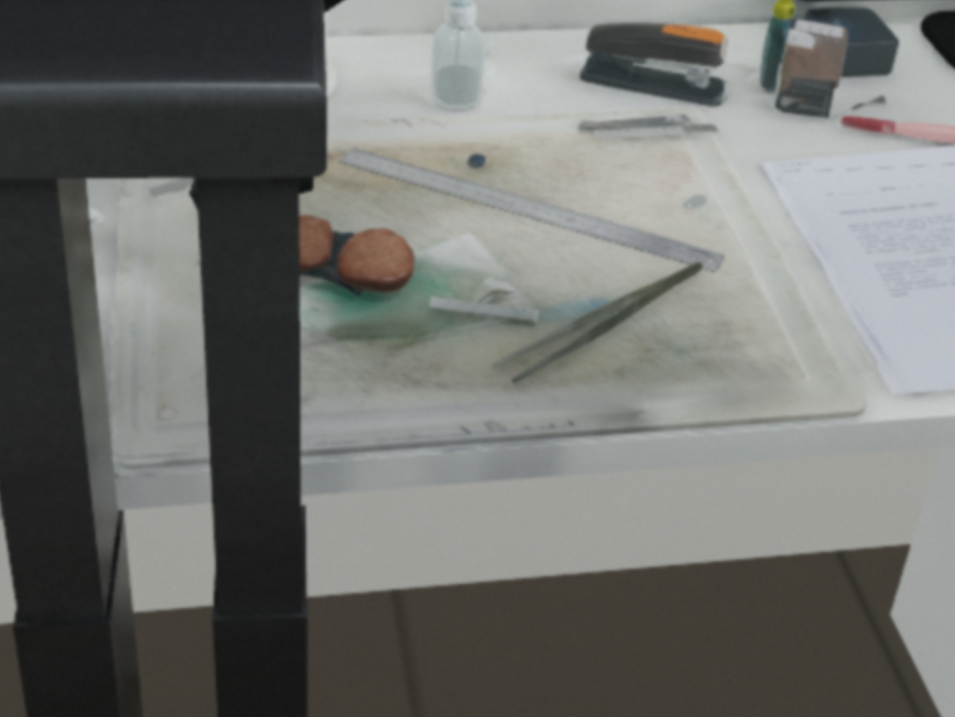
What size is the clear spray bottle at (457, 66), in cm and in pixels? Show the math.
Real span ≈ 7.4 cm
Endpoints: (457, 26), (457, 108)
Span in pixels = 108 - 26 = 82 px
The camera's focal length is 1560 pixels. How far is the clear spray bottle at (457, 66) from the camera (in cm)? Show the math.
Distance from the camera = focal length * real span / span in pixels = 1560 * 7.4 / 82 = 140.8 cm
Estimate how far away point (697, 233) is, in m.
1.223
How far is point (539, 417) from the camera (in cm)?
103.7
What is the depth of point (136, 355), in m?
1.069
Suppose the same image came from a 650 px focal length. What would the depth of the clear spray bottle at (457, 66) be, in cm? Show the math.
Distance from the camera = focal length * real span / span in pixels = 650 * 7.4 / 82 = 58.7 cm
